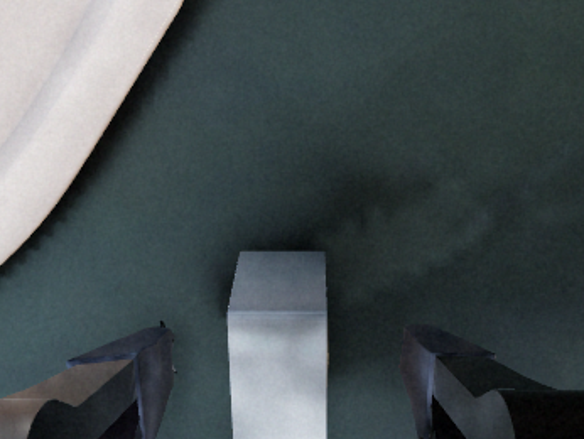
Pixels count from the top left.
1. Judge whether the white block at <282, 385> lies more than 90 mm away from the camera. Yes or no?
yes
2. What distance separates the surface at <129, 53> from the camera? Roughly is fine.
roughly 18 cm
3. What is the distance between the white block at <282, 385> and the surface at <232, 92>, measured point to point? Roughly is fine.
roughly 7 cm
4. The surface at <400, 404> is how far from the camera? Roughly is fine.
roughly 23 cm
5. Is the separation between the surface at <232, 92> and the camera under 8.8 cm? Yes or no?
no
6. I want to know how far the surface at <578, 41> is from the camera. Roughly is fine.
roughly 19 cm
